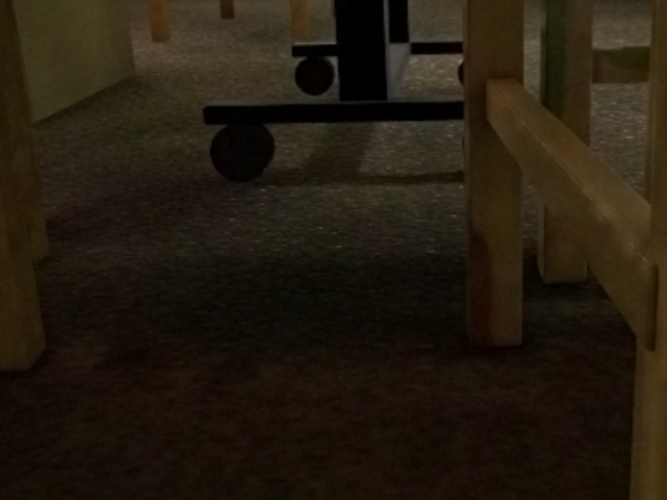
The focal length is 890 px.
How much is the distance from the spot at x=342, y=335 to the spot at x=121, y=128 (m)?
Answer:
0.94 m.
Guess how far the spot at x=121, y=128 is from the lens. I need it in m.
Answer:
1.53 m.
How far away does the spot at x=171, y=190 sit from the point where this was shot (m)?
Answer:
1.14 m.
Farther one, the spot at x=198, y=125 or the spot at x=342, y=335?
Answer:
The spot at x=198, y=125.
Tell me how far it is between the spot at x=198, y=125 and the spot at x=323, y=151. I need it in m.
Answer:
0.32 m.
